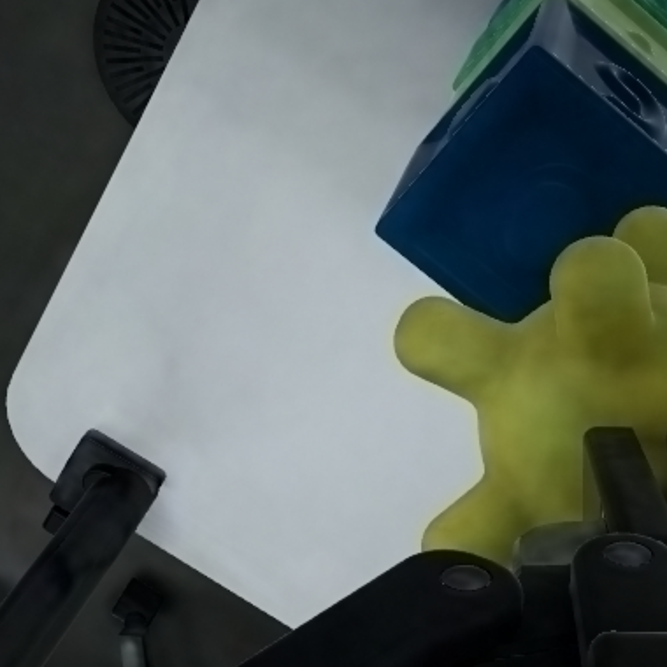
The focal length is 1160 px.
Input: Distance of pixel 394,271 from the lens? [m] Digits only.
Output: 0.494
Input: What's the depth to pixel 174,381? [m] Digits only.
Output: 0.550
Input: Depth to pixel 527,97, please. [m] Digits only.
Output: 0.230
